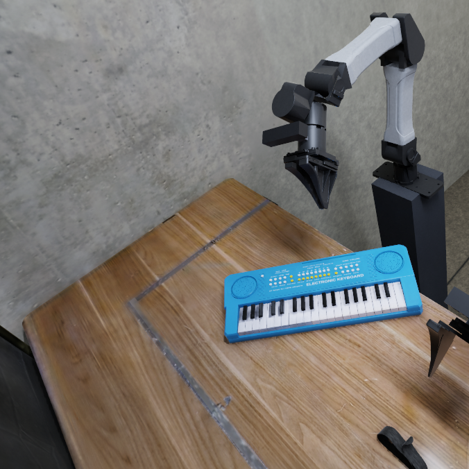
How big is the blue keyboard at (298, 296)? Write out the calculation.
Actual size ≈ 42.6 cm
Opposite edges: (224, 308), (415, 278)
Size in pixels = √((415 − 224)² + (308 − 278)²) = 193 px
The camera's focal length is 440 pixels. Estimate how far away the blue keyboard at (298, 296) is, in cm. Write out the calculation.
Distance from the camera = focal length × actual size ÷ size in pixels = 440 × 42.6 ÷ 193 = 97.1 cm
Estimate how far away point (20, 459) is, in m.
0.740
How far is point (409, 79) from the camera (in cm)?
103.3
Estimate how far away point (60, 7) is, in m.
1.002
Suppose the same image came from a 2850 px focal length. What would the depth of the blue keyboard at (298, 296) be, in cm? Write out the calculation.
Distance from the camera = focal length × actual size ÷ size in pixels = 2850 × 42.6 ÷ 193 = 629.1 cm
